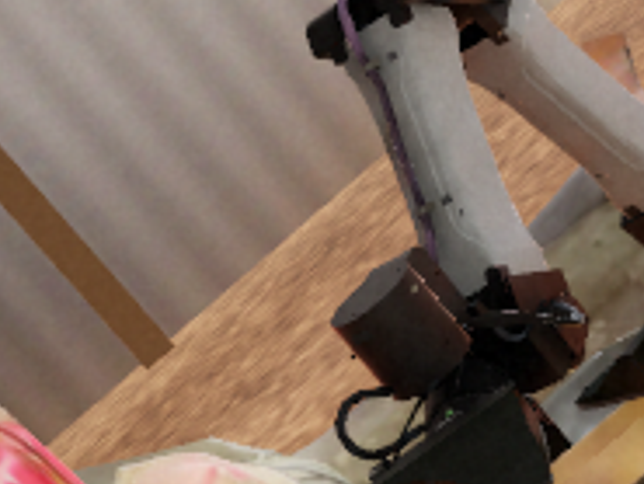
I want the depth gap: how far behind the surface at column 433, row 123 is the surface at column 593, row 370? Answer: Roughly 88.5 cm.
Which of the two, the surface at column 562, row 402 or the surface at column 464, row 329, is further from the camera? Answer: The surface at column 562, row 402.
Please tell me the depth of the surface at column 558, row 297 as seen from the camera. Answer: Roughly 109.6 cm.
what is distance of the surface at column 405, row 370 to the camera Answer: Roughly 103.5 cm.
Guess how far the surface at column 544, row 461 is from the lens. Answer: Roughly 89.6 cm.
